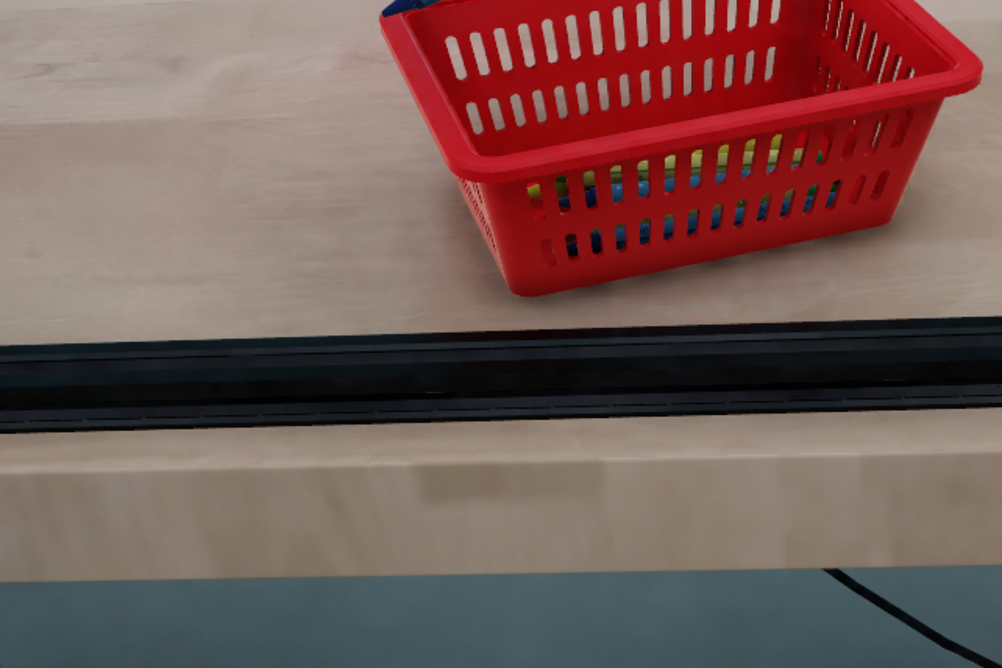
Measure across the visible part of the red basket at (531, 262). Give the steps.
True span ≈ 16.0 cm
Edge pixels: (441, 154), (966, 46)
Span in the image = √((966 - 441)² + (154 - 46)²) = 536 px
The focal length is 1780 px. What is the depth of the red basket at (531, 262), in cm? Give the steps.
Depth = focal length · true span / span in the image = 1780 · 16.0 / 536 = 53.1 cm
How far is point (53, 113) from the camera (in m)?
0.64
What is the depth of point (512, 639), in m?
1.54
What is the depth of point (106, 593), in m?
1.62
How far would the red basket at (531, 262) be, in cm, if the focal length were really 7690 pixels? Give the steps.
Depth = focal length · true span / span in the image = 7690 · 16.0 / 536 = 229.6 cm
